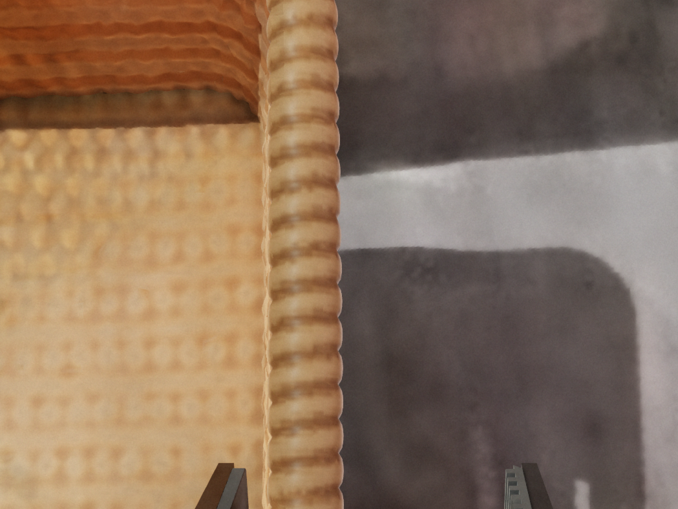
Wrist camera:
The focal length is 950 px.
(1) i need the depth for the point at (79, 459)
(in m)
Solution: About 0.267 metres.
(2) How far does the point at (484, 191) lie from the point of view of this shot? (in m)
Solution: About 0.427 metres.
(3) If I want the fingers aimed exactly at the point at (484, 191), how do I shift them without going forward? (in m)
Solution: Right: 0.040 metres and up: 0.027 metres.
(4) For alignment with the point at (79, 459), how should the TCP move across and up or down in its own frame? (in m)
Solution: Left: 0.086 metres and down: 0.015 metres.
